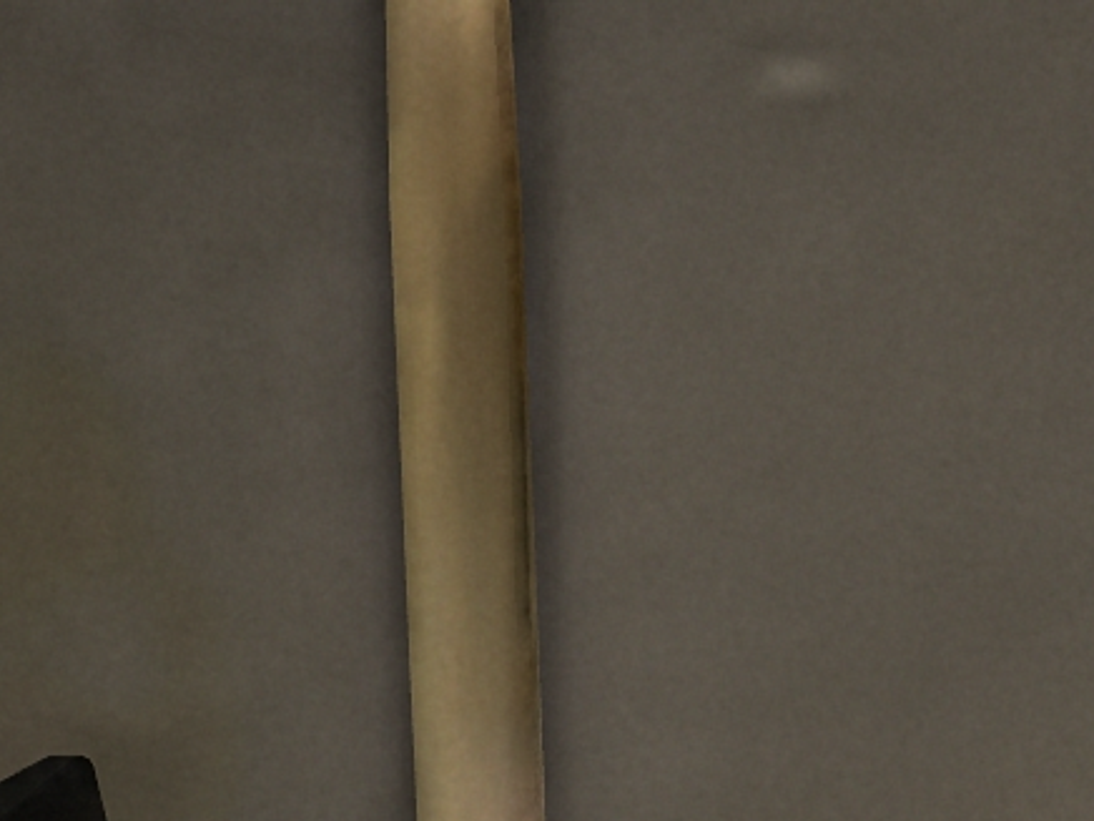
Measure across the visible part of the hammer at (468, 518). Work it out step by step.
Physical size: about 2.5 cm
Endpoints: (404, 521), (534, 515)
Size in pixels = sqrt((534 - 404)^2 + (521 - 515)^2) = 130 px
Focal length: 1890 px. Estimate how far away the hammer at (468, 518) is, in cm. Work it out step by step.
Distance from the camera = focal length * physical size / size in pixels = 1890 * 2.5 / 130 = 36.3 cm
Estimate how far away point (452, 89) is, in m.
0.348
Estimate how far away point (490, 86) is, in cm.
35.0
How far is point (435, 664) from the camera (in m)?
0.379
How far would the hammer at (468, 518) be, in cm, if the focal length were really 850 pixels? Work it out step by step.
Distance from the camera = focal length * physical size / size in pixels = 850 * 2.5 / 130 = 16.3 cm
